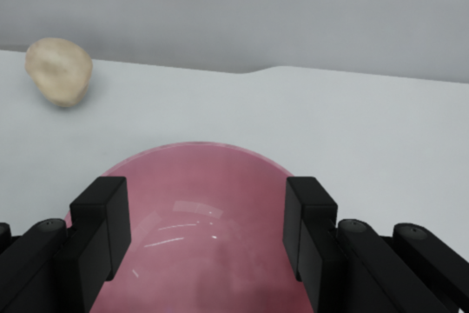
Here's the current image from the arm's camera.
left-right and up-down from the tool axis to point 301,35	Right: 9.3 cm, then up: 5.7 cm.
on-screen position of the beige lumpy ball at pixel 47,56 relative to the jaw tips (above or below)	Above.
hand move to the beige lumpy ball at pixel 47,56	Left: 15.4 cm, then up: 3.7 cm, then forward: 24.7 cm.
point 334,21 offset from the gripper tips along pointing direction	30.0 cm.
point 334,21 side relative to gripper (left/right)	Right.
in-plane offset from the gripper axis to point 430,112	Right: 22.3 cm, then down: 2.0 cm.
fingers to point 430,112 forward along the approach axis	27.5 cm.
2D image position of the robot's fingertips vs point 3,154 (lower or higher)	Lower.
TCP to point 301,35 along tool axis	31.3 cm.
